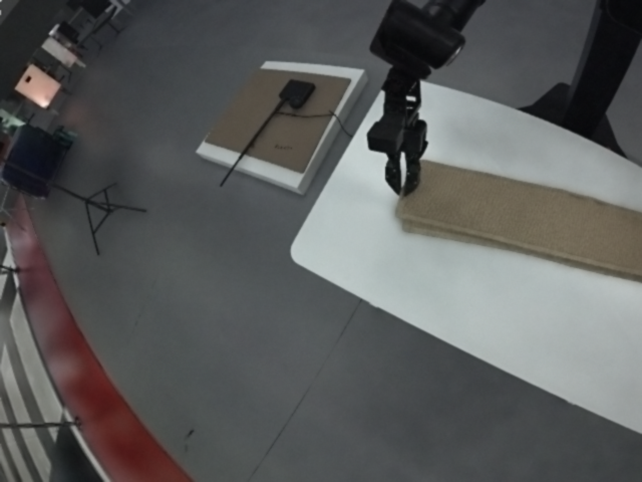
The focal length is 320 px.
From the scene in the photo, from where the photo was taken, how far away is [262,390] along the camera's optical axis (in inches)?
58.70

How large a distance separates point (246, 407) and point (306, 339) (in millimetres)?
507

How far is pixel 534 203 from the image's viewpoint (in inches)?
23.07

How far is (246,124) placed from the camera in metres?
1.907

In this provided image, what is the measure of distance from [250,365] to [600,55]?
1.996 m

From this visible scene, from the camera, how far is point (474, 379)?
3.886 feet

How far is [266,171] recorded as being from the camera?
1.745 metres

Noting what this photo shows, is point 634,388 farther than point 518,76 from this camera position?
No

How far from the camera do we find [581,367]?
463 millimetres

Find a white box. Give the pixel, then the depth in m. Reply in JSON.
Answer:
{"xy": [293, 179], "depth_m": 1.666}

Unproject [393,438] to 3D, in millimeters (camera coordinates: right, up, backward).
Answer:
(326, -883, -1221)

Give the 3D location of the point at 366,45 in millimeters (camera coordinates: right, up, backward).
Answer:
(317, 1353, -1921)

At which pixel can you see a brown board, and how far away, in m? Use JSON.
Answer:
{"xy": [295, 137], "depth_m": 1.735}

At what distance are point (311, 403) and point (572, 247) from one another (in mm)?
1286

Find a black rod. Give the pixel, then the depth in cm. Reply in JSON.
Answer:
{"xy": [298, 88], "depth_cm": 177.9}

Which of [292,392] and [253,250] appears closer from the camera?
[292,392]

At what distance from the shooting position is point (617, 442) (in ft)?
2.660

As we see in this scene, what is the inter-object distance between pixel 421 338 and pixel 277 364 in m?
0.712

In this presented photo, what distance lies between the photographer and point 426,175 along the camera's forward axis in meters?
0.680

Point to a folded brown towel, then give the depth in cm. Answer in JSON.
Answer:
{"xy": [618, 234], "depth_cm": 49.1}

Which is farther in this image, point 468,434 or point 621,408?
point 468,434
